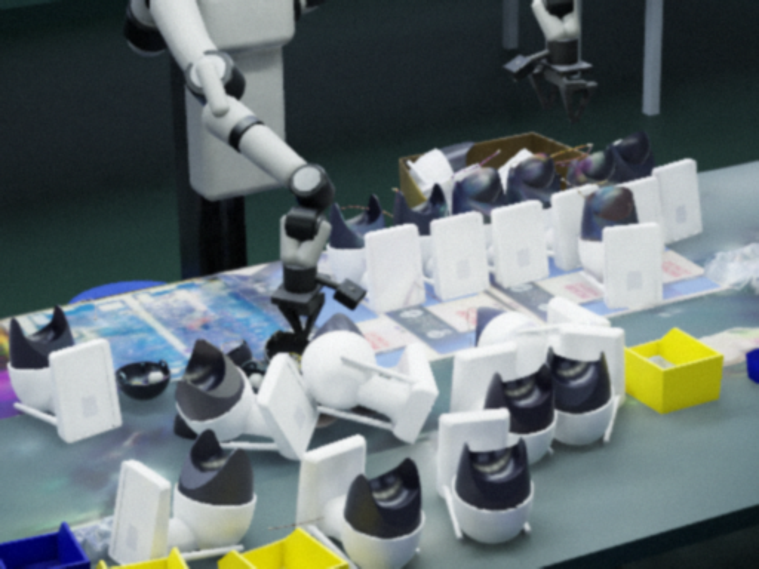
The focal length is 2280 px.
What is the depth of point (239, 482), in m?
3.175
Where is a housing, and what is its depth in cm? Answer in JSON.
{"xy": [217, 507], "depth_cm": 316.5}
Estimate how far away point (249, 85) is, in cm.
413.3
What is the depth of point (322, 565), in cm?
307.7
